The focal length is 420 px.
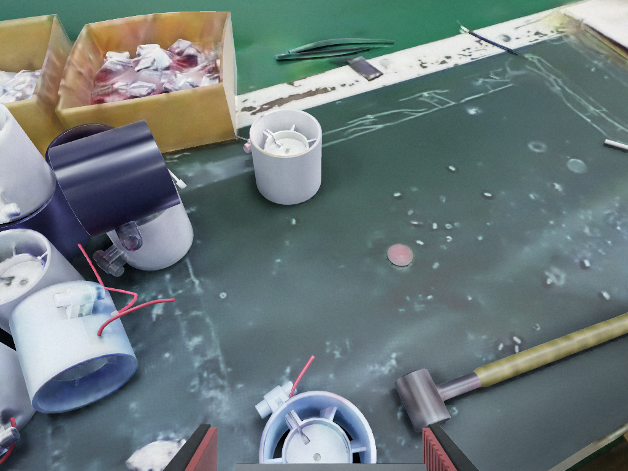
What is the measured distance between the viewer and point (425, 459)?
17.3cm

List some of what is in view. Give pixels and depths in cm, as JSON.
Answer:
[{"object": "white plastic housing", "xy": [279, 140], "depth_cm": 35.3}, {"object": "tweezers", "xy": [324, 53], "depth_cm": 50.8}, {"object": "light blue plastic housing", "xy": [321, 406], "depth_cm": 23.3}, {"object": "hammer", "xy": [429, 406], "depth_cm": 24.5}]

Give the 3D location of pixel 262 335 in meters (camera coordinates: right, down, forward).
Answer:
(-0.035, 0.069, 0.292)

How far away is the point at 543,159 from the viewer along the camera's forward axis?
39.0cm

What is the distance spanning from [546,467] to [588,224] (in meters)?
0.20

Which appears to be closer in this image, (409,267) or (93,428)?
(93,428)

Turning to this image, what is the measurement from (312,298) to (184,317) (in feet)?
0.30

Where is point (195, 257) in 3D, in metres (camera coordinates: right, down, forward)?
(-0.091, 0.017, 0.328)

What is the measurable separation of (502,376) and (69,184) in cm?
27.6

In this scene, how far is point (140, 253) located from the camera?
0.30 meters

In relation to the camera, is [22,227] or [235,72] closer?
[22,227]

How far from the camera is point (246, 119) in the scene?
41.9cm

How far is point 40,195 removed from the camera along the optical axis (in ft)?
0.92

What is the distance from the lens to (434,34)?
1.774 feet

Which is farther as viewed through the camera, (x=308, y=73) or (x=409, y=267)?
(x=308, y=73)

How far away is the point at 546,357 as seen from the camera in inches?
10.64

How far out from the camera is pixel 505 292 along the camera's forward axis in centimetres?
31.2

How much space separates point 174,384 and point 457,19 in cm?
55.4
